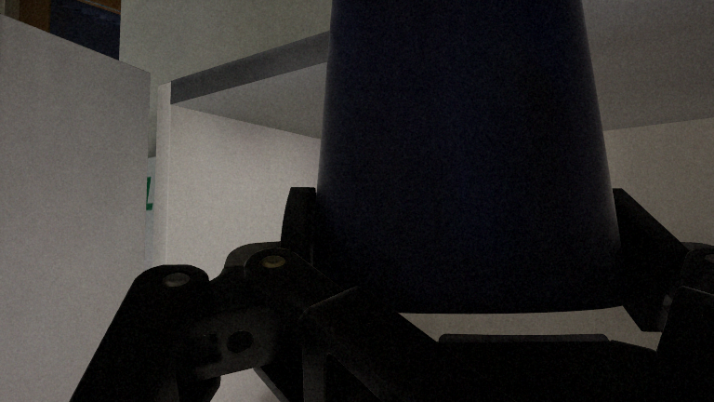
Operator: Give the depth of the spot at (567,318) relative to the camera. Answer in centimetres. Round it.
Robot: 51 centimeters
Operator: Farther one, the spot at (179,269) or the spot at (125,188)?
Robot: The spot at (125,188)
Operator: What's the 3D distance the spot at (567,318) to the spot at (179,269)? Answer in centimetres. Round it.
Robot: 47 centimeters
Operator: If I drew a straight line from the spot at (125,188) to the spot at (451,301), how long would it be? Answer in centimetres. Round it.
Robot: 32 centimeters
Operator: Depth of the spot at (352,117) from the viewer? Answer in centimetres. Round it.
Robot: 13 centimeters
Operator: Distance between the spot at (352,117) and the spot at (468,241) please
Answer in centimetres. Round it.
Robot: 4 centimeters
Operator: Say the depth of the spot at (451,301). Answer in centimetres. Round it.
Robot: 11 centimeters
